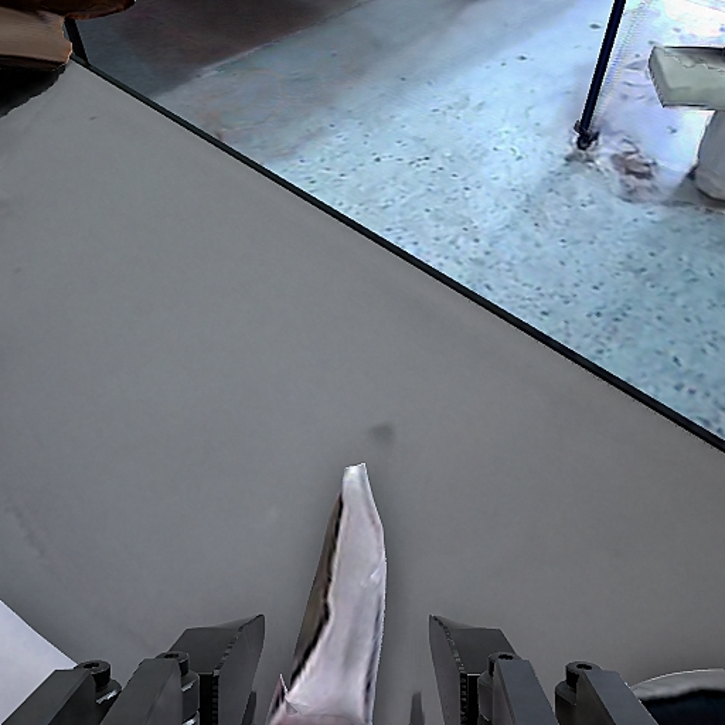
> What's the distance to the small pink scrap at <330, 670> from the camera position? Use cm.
about 18.5 cm
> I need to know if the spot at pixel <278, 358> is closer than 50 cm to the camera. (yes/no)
yes
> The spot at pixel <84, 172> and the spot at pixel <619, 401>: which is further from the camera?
the spot at pixel <84, 172>
